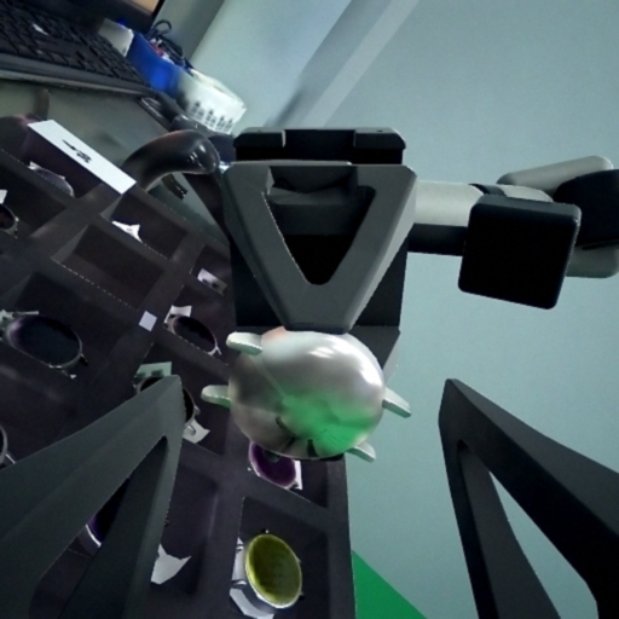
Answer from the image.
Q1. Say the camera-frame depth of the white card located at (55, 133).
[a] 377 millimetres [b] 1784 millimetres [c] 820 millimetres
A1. [a] 377 millimetres

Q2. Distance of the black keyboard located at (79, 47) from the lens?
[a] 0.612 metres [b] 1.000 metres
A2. [a] 0.612 metres

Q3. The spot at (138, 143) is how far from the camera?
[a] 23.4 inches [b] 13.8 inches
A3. [a] 23.4 inches

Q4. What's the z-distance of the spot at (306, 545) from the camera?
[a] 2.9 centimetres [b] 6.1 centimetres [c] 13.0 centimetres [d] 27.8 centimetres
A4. [d] 27.8 centimetres

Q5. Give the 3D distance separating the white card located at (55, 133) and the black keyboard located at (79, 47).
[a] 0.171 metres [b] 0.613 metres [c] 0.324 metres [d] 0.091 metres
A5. [c] 0.324 metres

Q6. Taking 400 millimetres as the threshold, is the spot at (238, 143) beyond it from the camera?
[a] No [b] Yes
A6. [a] No

